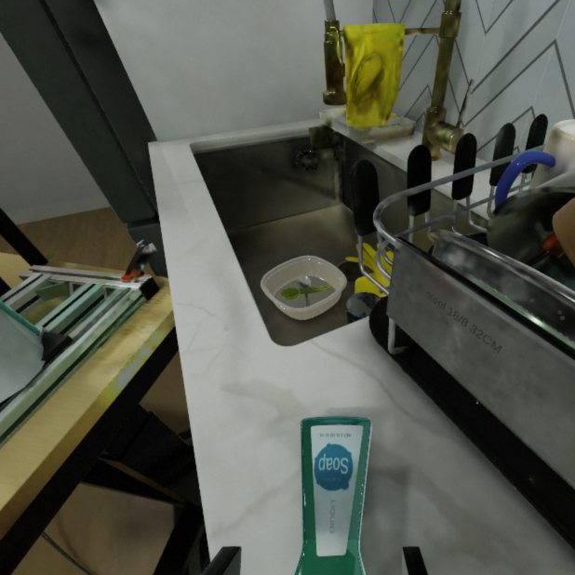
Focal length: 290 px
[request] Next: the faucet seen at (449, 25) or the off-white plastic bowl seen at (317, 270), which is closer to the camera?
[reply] the faucet
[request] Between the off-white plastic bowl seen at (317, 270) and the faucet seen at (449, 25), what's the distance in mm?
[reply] 500mm
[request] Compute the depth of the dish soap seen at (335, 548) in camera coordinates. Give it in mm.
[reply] 136mm
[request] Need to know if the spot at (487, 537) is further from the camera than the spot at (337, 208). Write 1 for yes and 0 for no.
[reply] 0
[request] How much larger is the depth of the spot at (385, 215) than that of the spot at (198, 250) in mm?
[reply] 319mm
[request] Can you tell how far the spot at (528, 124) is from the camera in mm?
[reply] 471mm
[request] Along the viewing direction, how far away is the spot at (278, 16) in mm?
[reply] 800mm
